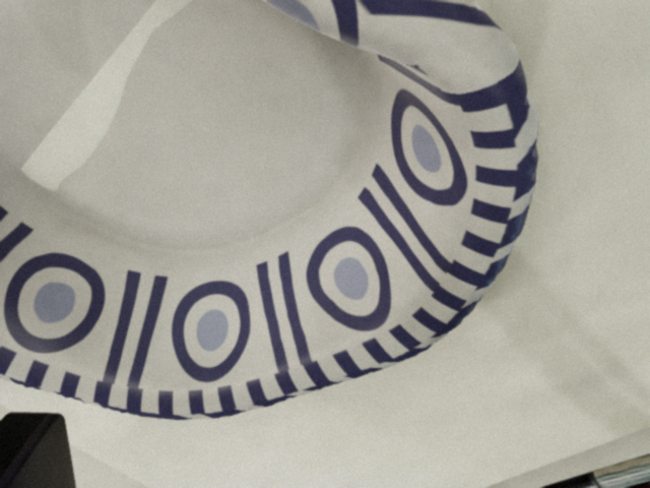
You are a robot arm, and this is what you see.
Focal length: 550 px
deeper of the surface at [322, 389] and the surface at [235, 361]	The surface at [322, 389].
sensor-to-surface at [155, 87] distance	126 millimetres.
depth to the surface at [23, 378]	135 millimetres.
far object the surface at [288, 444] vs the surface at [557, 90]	The surface at [288, 444].
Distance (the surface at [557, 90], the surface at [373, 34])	61 millimetres.
